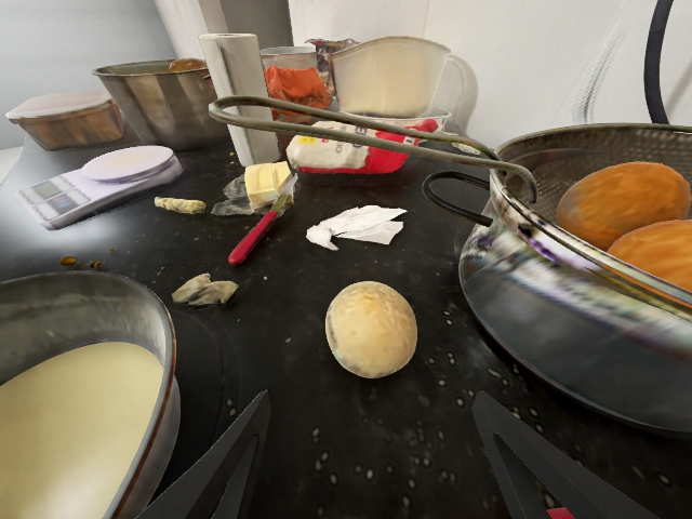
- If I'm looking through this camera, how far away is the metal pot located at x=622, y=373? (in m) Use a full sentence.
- Along the camera's viewing axis, the metal pot located at x=622, y=373 is 0.137 meters out.
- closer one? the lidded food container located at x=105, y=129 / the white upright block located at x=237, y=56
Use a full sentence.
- For the lidded food container located at x=105, y=129 versus the white upright block located at x=237, y=56, closer to the camera is the white upright block.
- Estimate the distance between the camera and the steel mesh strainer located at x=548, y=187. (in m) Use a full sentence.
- The steel mesh strainer located at x=548, y=187 appears at a camera distance of 0.247 meters.
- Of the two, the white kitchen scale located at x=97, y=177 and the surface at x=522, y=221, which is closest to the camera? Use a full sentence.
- Of the white kitchen scale located at x=97, y=177 and the surface at x=522, y=221, nearest the camera position is the surface at x=522, y=221.
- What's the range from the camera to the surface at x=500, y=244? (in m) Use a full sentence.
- The distance between the lens and the surface at x=500, y=244 is 0.181 meters.
